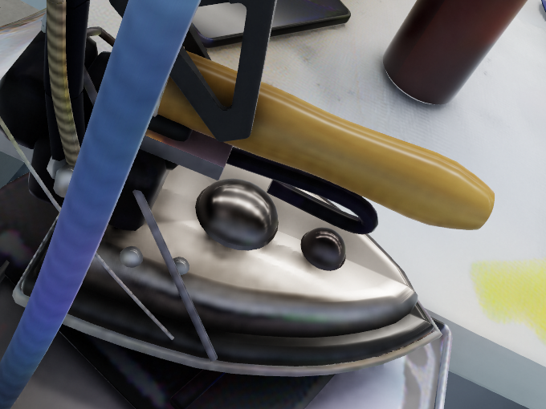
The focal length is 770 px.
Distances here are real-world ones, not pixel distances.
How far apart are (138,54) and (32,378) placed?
0.959 ft

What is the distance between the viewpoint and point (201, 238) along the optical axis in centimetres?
37.8

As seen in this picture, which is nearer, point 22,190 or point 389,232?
point 22,190

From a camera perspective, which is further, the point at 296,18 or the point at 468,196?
the point at 296,18

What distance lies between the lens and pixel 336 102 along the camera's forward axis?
573 millimetres

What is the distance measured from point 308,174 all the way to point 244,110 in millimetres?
57

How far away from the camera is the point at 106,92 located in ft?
0.36

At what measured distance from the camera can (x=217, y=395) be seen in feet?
1.26

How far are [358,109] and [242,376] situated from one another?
256 mm

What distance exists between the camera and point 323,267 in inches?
15.41

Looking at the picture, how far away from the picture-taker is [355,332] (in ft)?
1.31

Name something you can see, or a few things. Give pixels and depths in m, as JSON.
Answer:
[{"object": "braided cord", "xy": [67, 130], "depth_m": 0.308}]

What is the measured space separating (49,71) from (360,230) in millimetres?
169

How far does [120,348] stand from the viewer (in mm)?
381

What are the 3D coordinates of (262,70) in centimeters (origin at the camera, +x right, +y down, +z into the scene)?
(-0.4, -5.5, 31.6)

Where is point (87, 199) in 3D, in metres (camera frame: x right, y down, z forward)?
(-0.031, -0.001, 0.129)

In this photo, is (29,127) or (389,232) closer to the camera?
(29,127)

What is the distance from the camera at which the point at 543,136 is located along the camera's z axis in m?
0.65
